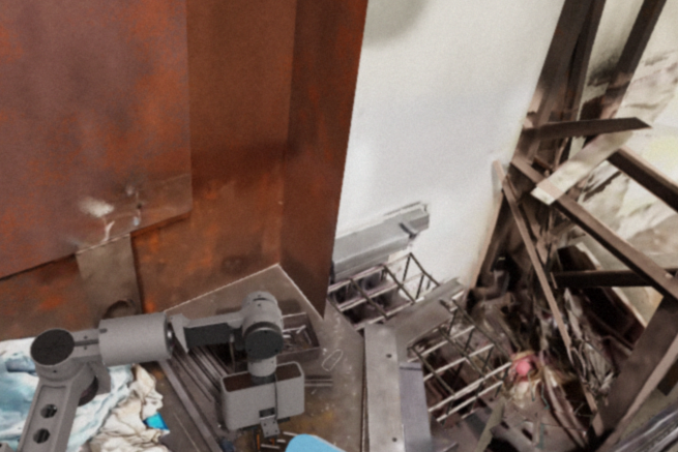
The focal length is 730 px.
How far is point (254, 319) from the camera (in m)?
1.086
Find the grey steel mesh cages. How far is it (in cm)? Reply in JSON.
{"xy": [464, 358], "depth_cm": 176.9}
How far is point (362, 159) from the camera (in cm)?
182.6
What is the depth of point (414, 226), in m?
1.967
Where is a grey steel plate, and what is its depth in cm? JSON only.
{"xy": [413, 434], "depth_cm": 143.1}
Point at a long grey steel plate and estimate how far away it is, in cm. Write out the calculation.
Pixel: (381, 405)
Endpoints: (366, 405), (400, 402)
Apparent size = √((400 - 366)² + (405 - 402)²) = 34 px
True size ≈ 7.0 cm
Depth = focal length · true size / apparent size = 730 · 7.0 / 34 = 150.3 cm
